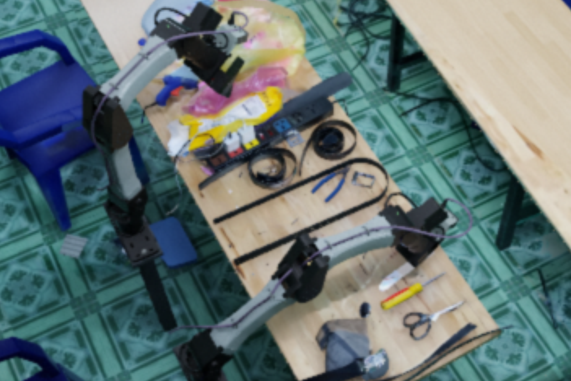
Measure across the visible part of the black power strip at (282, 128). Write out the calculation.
Real size ≈ 38.0 cm
Opposite edges: (208, 166), (331, 104)
Size in the image = √((331 − 208)² + (166 − 104)²) = 138 px
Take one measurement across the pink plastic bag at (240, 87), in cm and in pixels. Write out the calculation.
Real size ≈ 30.6 cm
Opposite edges: (180, 108), (287, 71)
Size in the image = √((287 − 180)² + (108 − 71)²) = 113 px
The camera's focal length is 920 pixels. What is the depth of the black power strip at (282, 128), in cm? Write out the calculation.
Depth = focal length × real size ÷ size in the image = 920 × 38.0 ÷ 138 = 253.3 cm
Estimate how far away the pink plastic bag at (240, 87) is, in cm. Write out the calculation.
Depth = focal length × real size ÷ size in the image = 920 × 30.6 ÷ 113 = 249.1 cm
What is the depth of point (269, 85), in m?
2.463
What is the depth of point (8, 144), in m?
2.539
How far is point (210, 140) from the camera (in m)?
2.413
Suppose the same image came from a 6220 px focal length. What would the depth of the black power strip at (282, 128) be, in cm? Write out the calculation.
Depth = focal length × real size ÷ size in the image = 6220 × 38.0 ÷ 138 = 1712.8 cm
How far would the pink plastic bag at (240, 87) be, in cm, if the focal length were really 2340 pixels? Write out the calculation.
Depth = focal length × real size ÷ size in the image = 2340 × 30.6 ÷ 113 = 633.7 cm
